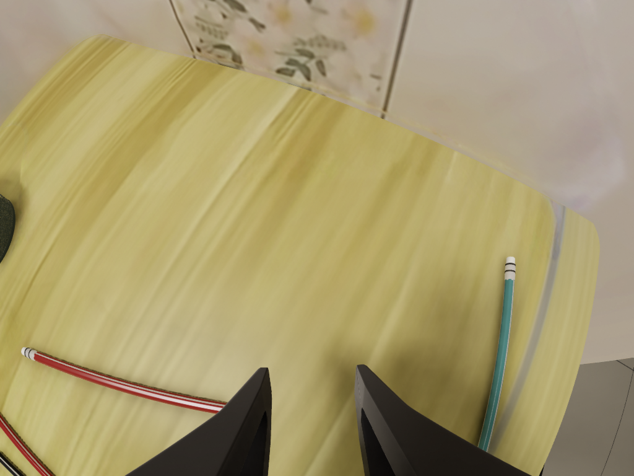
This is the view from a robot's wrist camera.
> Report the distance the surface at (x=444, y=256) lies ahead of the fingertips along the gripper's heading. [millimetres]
108 millimetres
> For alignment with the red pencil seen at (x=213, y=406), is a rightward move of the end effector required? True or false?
False
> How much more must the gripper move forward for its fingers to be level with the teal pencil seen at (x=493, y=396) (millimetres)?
41 millimetres
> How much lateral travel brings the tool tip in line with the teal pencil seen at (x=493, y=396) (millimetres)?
Right: 113 millimetres
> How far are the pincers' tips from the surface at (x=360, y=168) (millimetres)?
165 millimetres
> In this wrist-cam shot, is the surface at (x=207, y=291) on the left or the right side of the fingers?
Left
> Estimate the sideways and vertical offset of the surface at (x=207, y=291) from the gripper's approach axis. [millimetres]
Left: 65 millimetres, then down: 18 millimetres
